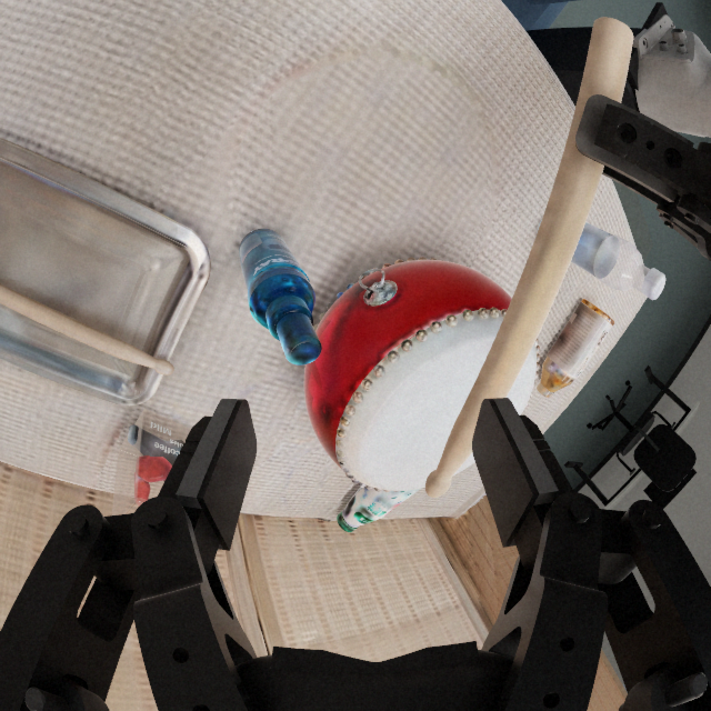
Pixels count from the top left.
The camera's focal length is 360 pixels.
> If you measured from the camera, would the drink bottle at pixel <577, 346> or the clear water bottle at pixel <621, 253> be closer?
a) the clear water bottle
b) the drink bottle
a
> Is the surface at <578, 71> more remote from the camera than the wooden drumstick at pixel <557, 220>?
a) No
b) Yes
b
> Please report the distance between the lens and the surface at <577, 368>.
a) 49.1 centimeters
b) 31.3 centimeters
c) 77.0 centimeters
a
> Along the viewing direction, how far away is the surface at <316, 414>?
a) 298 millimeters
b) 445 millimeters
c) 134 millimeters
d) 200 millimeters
a
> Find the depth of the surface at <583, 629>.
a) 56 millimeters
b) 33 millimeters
b
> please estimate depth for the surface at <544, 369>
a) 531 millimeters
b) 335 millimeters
a
